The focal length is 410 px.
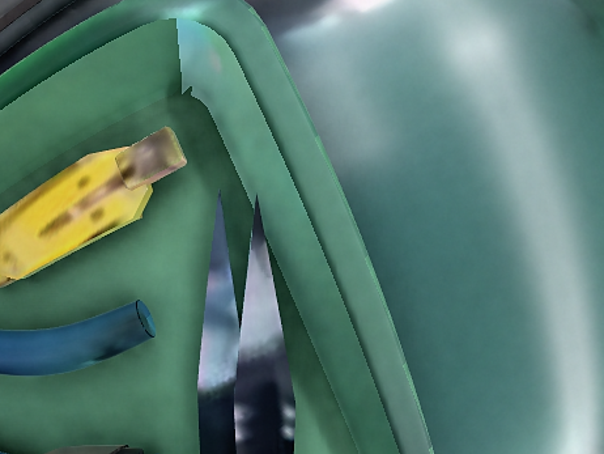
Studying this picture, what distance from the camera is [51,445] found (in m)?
0.084

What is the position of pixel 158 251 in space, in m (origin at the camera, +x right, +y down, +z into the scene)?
(-0.031, 0.005, 0.085)

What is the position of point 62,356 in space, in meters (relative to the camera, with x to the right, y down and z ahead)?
(-0.051, 0.026, 0.072)

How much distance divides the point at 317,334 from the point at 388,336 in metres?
0.020

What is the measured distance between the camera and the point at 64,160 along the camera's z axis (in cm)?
8.2

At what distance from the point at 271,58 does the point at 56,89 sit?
0.041m

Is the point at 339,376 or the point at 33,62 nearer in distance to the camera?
the point at 33,62

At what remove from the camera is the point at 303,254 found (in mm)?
75

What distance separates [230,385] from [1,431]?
0.239 ft

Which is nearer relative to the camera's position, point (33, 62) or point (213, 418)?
point (33, 62)

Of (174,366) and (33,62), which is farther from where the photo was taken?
(174,366)

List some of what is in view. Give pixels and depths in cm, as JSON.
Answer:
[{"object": "yellow cutter", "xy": [101, 183], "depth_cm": 7.2}]

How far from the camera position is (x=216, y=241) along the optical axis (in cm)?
8.2

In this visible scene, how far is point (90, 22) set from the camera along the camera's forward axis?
0.060m

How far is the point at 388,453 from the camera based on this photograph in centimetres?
7.7

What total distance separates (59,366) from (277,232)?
56 mm

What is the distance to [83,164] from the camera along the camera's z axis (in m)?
0.071

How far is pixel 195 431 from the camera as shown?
0.286ft
